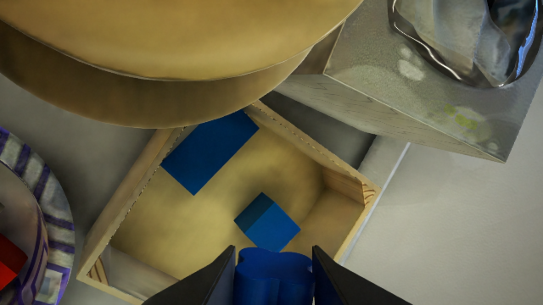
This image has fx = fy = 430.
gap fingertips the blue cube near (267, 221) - 0.083 metres
